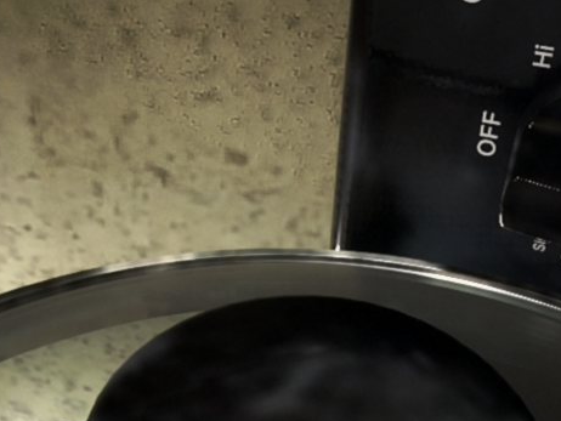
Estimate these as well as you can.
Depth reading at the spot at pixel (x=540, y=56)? 19.4 cm
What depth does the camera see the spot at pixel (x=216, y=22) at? 32.6 cm
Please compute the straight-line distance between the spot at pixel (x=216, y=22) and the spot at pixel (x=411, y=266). 18.9 cm
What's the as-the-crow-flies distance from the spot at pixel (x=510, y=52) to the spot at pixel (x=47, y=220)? 25.8 cm
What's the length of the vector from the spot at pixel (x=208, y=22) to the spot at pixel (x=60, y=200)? 11.8 cm
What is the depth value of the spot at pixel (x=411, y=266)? 16.8 cm
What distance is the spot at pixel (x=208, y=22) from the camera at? 32.7 cm
